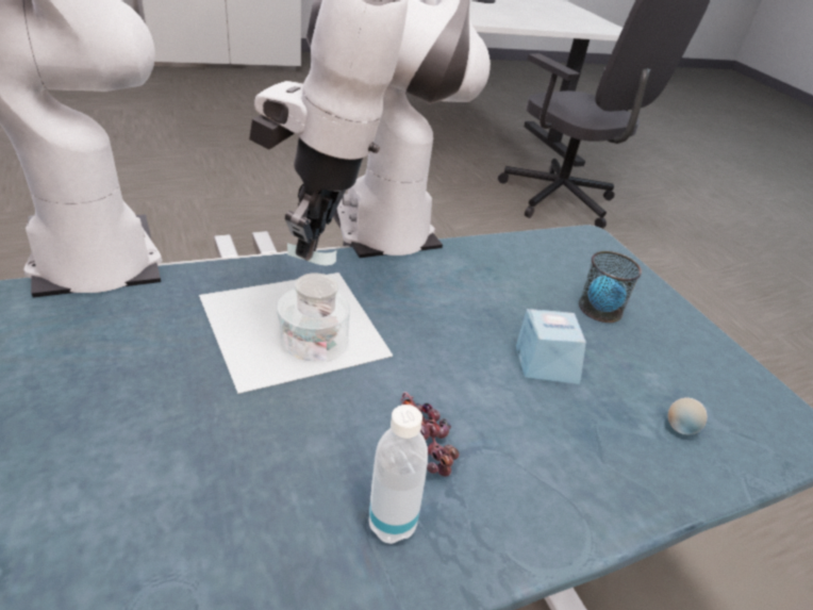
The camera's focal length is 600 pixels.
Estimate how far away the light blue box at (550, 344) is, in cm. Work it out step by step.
Physical span ≈ 10.8 cm
Opposite edges: (546, 380), (555, 310)
Span in the image = √((555 - 546)² + (380 - 310)²) = 71 px
Distance = focal length × physical span / span in the image = 600 × 10.8 / 71 = 91.3 cm
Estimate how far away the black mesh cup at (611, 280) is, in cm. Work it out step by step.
Physical span ≈ 12.9 cm
Opposite edges: (598, 321), (620, 253)
Span in the image = √((620 - 598)² + (321 - 253)²) = 71 px
Distance = focal length × physical span / span in the image = 600 × 12.9 / 71 = 109.0 cm
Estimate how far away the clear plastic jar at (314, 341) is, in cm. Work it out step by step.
Physical span ≈ 9.3 cm
Opposite edges: (282, 342), (347, 341)
Span in the image = √((347 - 282)² + (342 - 341)²) = 65 px
Distance = focal length × physical span / span in the image = 600 × 9.3 / 65 = 85.8 cm
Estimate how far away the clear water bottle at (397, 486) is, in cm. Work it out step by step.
Physical span ≈ 5.4 cm
Opposite edges: (372, 483), (423, 490)
Span in the image = √((423 - 372)² + (490 - 483)²) = 51 px
Distance = focal length × physical span / span in the image = 600 × 5.4 / 51 = 63.5 cm
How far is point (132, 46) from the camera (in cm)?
73.8
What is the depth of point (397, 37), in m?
0.60
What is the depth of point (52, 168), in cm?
78.3
